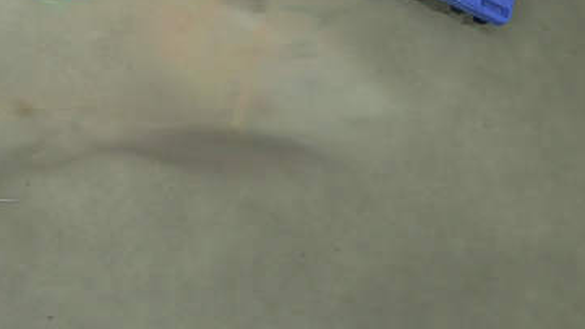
The 3D distance between the spot at pixel (216, 143) and the spot at pixel (221, 33) comes to 0.3m.
The z-distance from the camera to the spot at pixel (59, 190) is 2.5m.
Along the camera's viewing axis, the spot at pixel (221, 33) is 2.8m out.
The spot at pixel (208, 200) has a depth from the camera of 2.7m.
